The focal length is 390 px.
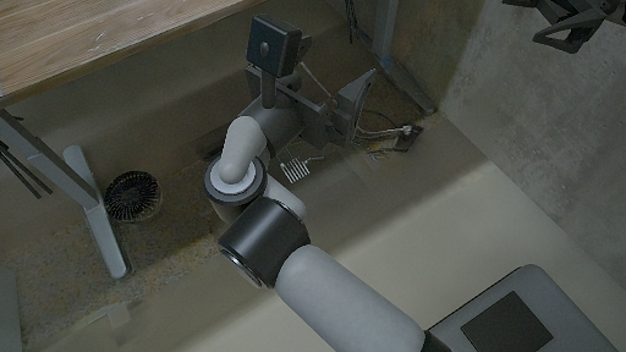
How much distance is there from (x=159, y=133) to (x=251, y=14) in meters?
0.86

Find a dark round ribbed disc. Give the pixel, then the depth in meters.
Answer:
(121, 203), 1.452 meters

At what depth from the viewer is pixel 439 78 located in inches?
63.82

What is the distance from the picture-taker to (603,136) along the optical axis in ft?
3.67

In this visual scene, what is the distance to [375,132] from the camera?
5.267 ft

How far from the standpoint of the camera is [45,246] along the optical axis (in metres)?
1.47

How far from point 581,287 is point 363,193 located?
796mm

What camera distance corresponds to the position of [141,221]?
1467 mm

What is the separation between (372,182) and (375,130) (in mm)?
261

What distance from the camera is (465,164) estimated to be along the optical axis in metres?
1.58

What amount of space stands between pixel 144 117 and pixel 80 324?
88.2 centimetres

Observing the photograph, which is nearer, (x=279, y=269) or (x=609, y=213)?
(x=279, y=269)

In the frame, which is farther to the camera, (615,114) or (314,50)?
(314,50)

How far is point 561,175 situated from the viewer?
1.31 m

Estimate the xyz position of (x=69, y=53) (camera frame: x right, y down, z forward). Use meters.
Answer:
(-0.447, -0.225, 0.722)

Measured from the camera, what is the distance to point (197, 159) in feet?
5.39

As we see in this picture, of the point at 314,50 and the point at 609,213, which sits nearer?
the point at 609,213

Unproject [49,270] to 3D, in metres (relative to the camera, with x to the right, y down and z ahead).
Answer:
(-0.950, 0.342, 1.421)

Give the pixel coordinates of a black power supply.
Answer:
[399,143]
